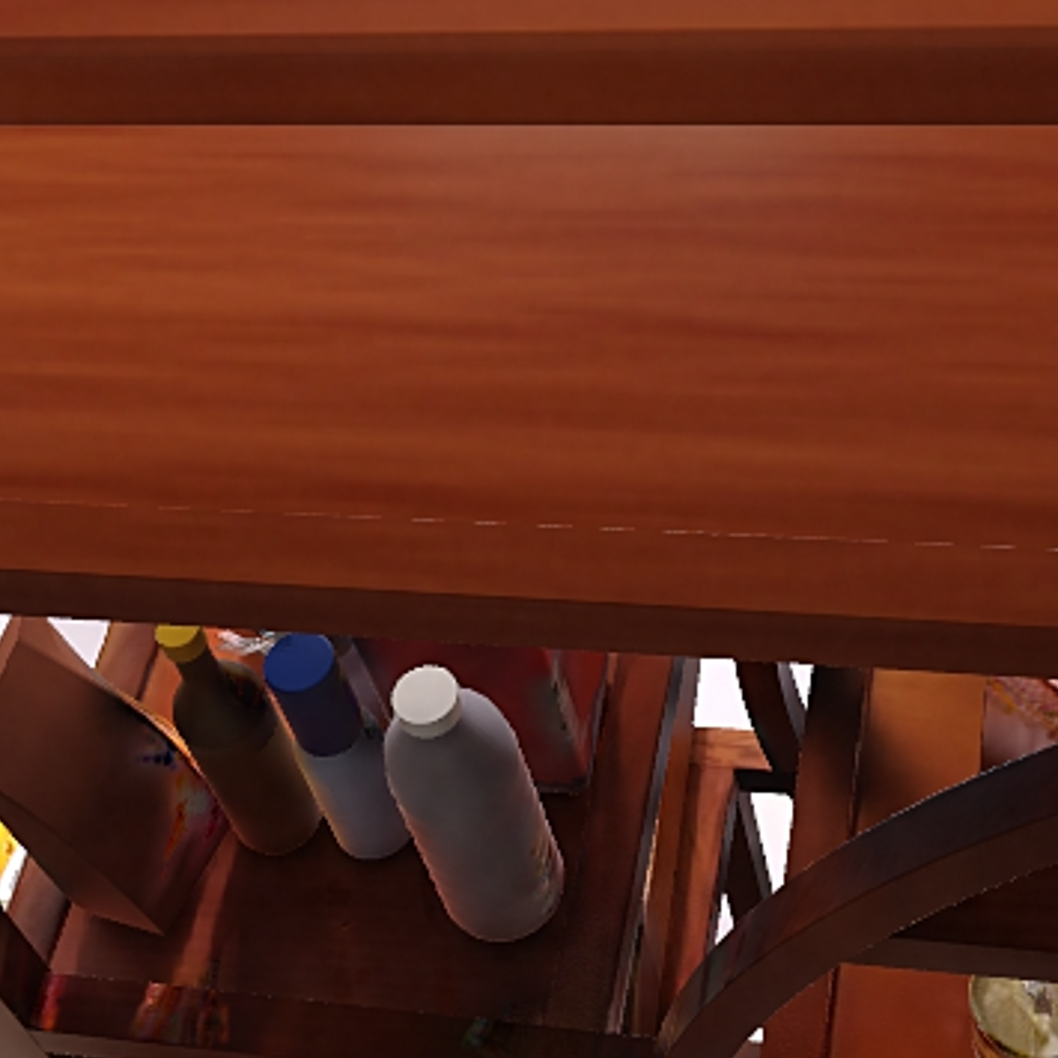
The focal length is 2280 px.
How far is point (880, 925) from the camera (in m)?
0.843
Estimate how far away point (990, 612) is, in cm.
68.3
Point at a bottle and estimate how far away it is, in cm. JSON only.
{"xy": [514, 853], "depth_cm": 103.0}
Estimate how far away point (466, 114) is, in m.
0.547
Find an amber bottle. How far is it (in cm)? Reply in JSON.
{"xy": [236, 740], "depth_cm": 106.1}
